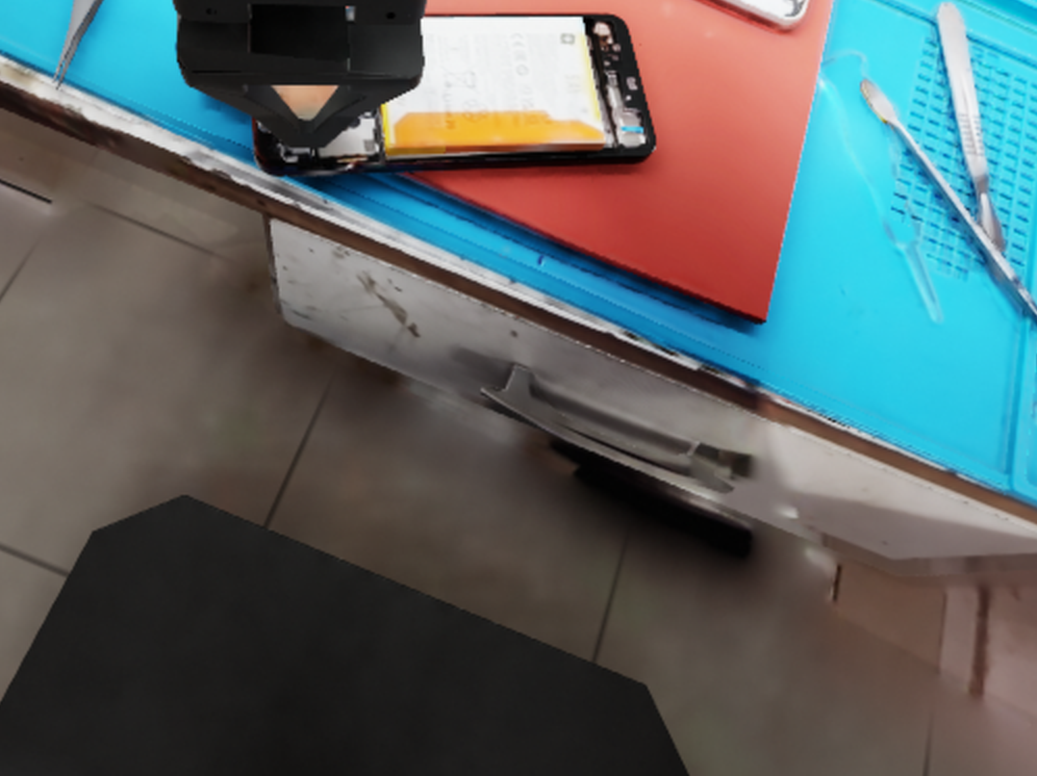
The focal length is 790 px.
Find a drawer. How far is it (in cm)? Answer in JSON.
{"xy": [917, 537], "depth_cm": 39.3}
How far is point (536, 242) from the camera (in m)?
0.318
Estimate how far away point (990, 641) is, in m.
1.080
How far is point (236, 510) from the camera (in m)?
1.000
